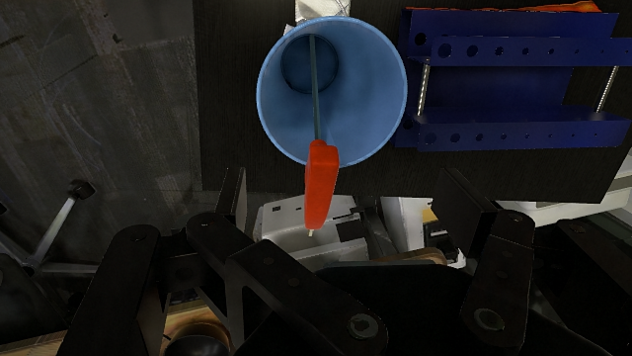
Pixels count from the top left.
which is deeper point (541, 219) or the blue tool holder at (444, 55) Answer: point (541, 219)
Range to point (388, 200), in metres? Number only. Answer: 1.320
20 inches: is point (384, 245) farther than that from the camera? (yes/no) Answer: yes
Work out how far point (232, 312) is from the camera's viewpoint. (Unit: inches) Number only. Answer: 3.6
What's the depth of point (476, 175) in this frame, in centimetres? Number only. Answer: 39.6
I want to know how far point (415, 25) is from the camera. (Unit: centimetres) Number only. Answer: 28.6
